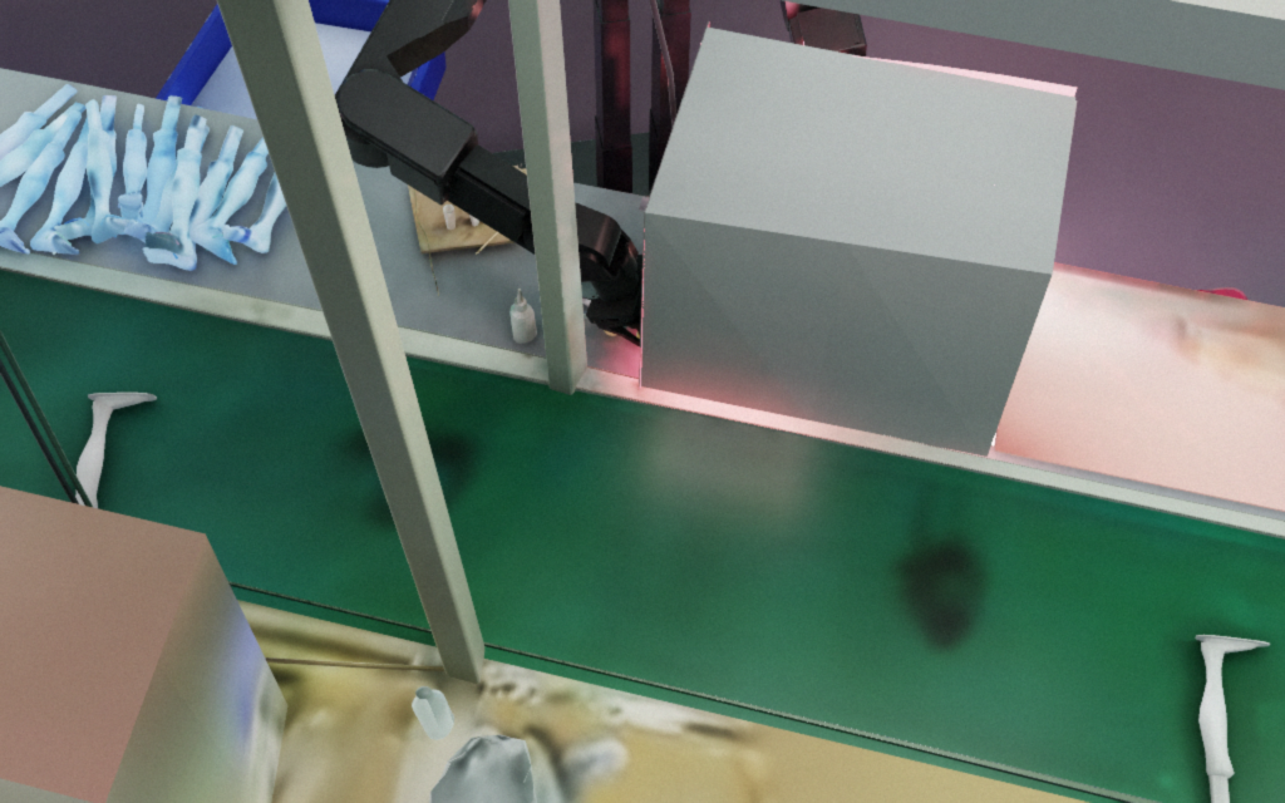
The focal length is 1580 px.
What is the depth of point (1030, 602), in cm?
190.2
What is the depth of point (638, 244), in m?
2.19
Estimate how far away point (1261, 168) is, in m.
3.39
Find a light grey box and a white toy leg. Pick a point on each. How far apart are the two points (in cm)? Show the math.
Light grey box: pixel (762, 284), depth ≈ 181.5 cm
White toy leg: pixel (88, 467), depth ≈ 196.8 cm
Difference across the image ≈ 85.7 cm
Depth difference = 196.8 − 181.5 = 15.3 cm
Distance = √(difference across the image² + depth difference²) = √(85.7² + 15.3²) = 87.1 cm
